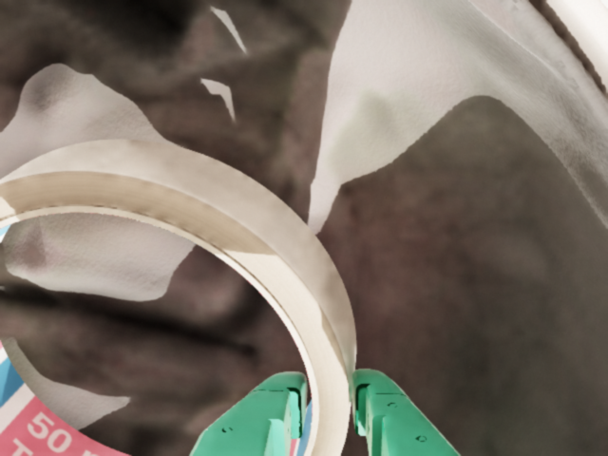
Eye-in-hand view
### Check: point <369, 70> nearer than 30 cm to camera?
yes

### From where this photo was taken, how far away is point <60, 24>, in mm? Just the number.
134

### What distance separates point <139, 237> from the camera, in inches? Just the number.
6.3

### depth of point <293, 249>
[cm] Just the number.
11.7

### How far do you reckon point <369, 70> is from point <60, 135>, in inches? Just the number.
2.9

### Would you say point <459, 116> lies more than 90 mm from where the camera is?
yes

